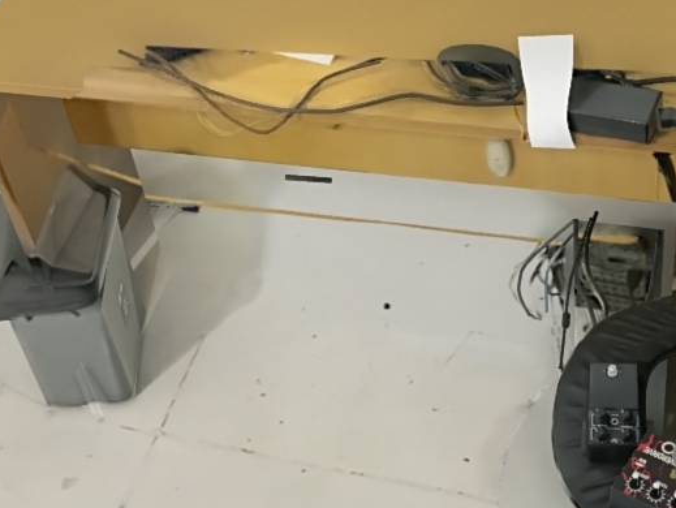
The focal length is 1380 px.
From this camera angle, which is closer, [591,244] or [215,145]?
[215,145]

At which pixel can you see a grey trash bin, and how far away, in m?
(52, 347), 2.242 m

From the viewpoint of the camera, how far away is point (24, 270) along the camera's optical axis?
215.4 cm

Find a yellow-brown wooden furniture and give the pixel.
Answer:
(390,158)

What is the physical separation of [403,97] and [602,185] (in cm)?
26.6

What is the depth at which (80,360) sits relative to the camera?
2.27 m

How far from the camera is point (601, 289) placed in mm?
2222

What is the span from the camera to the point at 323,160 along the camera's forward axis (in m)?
1.78

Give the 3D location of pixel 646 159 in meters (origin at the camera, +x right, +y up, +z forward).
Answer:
(0.366, 0.112, 1.626)

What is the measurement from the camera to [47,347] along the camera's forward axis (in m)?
2.24

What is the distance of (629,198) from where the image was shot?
66.16 inches

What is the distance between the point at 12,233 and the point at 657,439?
1.10 m

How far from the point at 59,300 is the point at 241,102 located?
24.18 inches

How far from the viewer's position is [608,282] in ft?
7.32

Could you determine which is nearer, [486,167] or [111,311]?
[486,167]

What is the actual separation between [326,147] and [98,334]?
0.63m

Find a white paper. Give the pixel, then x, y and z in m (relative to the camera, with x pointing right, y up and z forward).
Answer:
(546,78), at (0.249, 0.209, 1.640)

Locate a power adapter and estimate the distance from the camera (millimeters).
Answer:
[624, 100], 1597 millimeters

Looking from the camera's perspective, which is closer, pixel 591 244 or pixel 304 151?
pixel 304 151

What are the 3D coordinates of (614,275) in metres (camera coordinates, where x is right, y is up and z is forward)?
(0.449, -0.035, 2.239)

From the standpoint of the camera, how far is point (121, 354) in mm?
2307
